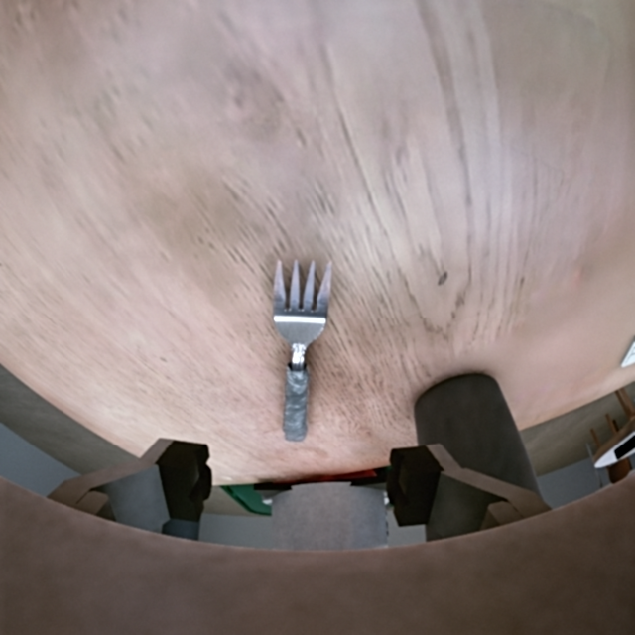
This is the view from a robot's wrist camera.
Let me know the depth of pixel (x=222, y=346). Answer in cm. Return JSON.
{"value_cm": 17.3}
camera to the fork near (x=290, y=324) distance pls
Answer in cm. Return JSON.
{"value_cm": 15.6}
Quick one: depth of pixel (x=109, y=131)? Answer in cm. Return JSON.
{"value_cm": 8.6}
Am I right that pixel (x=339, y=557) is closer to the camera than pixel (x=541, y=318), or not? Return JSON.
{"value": true}
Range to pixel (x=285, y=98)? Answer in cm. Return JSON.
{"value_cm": 8.6}
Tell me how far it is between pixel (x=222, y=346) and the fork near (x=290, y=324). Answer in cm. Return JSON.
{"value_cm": 4.5}
